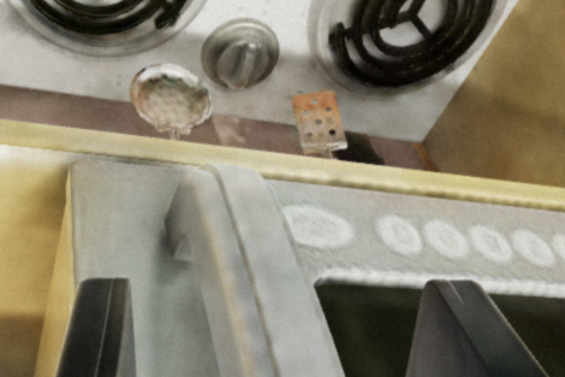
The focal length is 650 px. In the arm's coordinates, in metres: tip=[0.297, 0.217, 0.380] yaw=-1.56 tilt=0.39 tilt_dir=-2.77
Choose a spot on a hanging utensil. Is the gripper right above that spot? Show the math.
Hanging utensil: pixel (183, 100)
Spot straight below the gripper: above the picture
Error right in the picture ≈ 0.020 m
Error up in the picture ≈ -0.156 m
Picture right, in the arm's axes = (cos(yaw), sin(yaw)) = (cos(-1.56), sin(-1.56)) = (0.011, -1.000)
Picture up, in the arm's axes = (-sin(yaw), cos(yaw)) = (1.000, 0.011)
Move = error right * picture right + error up * picture up = 0.020 * (0.011, -1.000) + (-0.156) * (1.000, 0.011) = (-0.156, -0.022) m
Goal = tip + move = (0.297, 0.217) + (-0.156, -0.022) = (0.141, 0.195) m
Distance to move = sqrt((-0.156)^2 + (-0.022)^2) = 0.158 m
Lined up (within 0.02 m)? 0.158 >= 0.02, so no
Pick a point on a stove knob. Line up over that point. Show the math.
Stove knob: pixel (237, 68)
Spot straight below the gripper: above the picture
Error right in the picture ≈ 0.065 m
Error up in the picture ≈ -0.178 m
Picture right, in the arm's axes = (cos(yaw), sin(yaw)) = (cos(-1.56), sin(-1.56)) = (0.011, -1.000)
Picture up, in the arm's axes = (-sin(yaw), cos(yaw)) = (1.000, 0.011)
Move = error right * picture right + error up * picture up = 0.065 * (0.011, -1.000) + (-0.178) * (1.000, 0.011) = (-0.177, -0.067) m
Goal = tip + move = (0.297, 0.217) + (-0.177, -0.067) = (0.120, 0.150) m
Distance to move = sqrt((-0.177)^2 + (-0.067)^2) = 0.189 m
Already lined up (within 0.02 m)? 0.189 >= 0.02, so no
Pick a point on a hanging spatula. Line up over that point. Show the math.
Hanging spatula: pixel (328, 98)
Spot straight below the gripper: above the picture
Error right in the picture ≈ 0.114 m
Error up in the picture ≈ -0.174 m
Picture right, in the arm's axes = (cos(yaw), sin(yaw)) = (cos(-1.56), sin(-1.56)) = (0.011, -1.000)
Picture up, in the arm's axes = (-sin(yaw), cos(yaw)) = (1.000, 0.011)
Move = error right * picture right + error up * picture up = 0.114 * (0.011, -1.000) + (-0.174) * (1.000, 0.011) = (-0.173, -0.116) m
Goal = tip + move = (0.297, 0.217) + (-0.173, -0.116) = (0.124, 0.101) m
Distance to move = sqrt((-0.173)^2 + (-0.116)^2) = 0.208 m
Already lined up (within 0.02 m)? 0.208 >= 0.02, so no
